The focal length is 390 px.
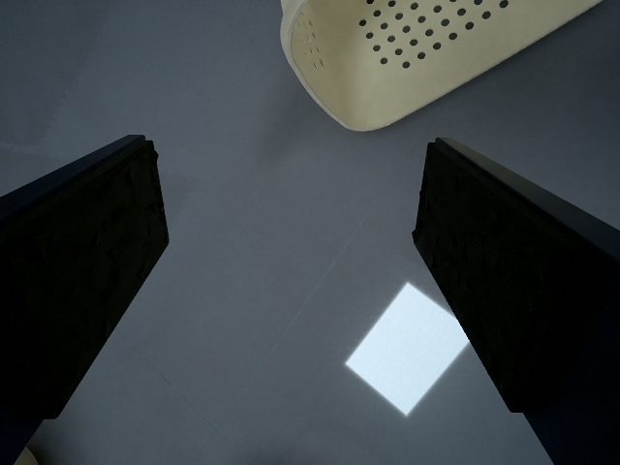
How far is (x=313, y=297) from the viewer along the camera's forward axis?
32.9 cm

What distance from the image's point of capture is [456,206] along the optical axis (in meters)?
0.070

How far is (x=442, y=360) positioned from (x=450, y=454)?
72 mm

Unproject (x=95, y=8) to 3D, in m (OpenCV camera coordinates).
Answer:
(-0.219, -0.229, 0.398)

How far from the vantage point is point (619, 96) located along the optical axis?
0.828 ft

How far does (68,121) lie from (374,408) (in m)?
0.418

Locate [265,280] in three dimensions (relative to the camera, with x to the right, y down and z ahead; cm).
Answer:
(-3.9, 4.2, 34.3)

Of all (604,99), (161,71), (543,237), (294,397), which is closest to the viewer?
(543,237)

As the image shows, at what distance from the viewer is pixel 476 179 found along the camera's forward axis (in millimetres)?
63

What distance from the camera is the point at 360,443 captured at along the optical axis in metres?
0.319

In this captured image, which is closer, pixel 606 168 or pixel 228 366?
pixel 606 168

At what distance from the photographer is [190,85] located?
1.191 feet

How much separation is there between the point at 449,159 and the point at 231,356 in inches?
12.88

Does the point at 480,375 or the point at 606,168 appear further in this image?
the point at 480,375

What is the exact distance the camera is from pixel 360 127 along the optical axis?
0.290 m

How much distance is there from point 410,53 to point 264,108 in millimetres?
126

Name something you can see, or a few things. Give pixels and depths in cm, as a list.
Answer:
- small cream basket [377,88]: 29.9 cm

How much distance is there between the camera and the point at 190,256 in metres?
0.370
